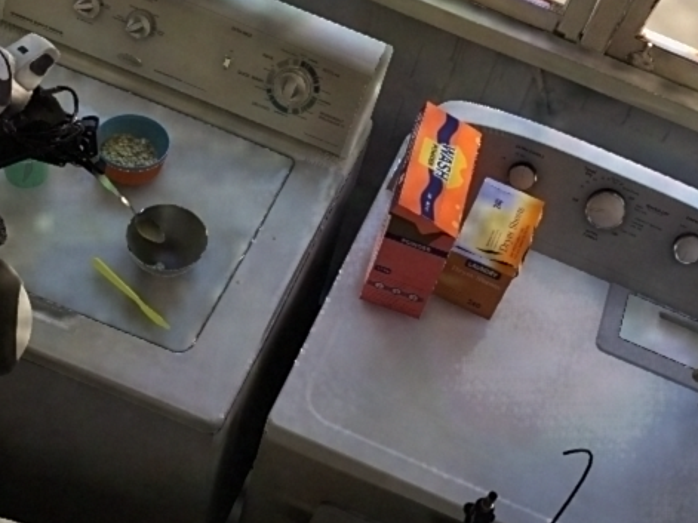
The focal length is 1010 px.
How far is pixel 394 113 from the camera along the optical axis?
6.867ft

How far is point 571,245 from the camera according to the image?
174.2 cm

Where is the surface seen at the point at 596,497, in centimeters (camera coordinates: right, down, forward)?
(36.9, 34.9, 150.9)

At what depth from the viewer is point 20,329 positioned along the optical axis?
91.1 cm

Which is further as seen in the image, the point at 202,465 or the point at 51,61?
the point at 202,465

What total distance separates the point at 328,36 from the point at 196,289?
489mm

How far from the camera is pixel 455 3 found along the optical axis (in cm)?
183.8

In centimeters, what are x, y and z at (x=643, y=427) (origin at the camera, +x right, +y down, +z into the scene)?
(46.6, 26.1, 159.6)

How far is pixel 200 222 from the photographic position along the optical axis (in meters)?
1.584

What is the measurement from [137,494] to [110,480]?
5.0cm

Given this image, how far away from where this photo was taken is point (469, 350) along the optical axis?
1.618 m

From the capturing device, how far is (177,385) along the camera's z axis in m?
1.490

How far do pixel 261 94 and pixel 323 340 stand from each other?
1.520 feet

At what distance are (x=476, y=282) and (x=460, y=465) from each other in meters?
0.289

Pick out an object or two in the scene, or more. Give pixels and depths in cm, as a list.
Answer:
- orange detergent box [402, 274]: 155.7 cm
- blue bowl [141, 128]: 170.2 cm

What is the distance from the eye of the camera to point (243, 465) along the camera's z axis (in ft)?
7.102

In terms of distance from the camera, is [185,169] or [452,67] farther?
[452,67]
